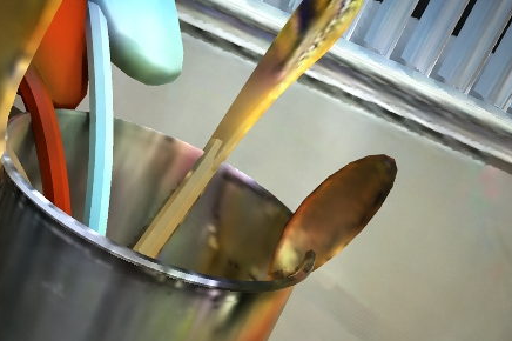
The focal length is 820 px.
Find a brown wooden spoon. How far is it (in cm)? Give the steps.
Position in the image: (372, 178)
Opposite edges: (305, 197), (350, 242)
Size in the image = √((350 - 305)² + (242 - 197)²) = 64 px
Actual size ≈ 2.5 cm
Depth = focal length × actual size / size in the image = 820 × 2.5 / 64 = 32.0 cm
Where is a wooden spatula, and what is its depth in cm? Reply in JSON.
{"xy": [321, 15], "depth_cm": 39.1}
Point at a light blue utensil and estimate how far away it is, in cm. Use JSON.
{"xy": [137, 52], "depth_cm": 37.8}
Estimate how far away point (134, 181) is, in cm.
38.6
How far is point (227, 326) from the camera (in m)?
0.283
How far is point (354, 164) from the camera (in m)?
0.329
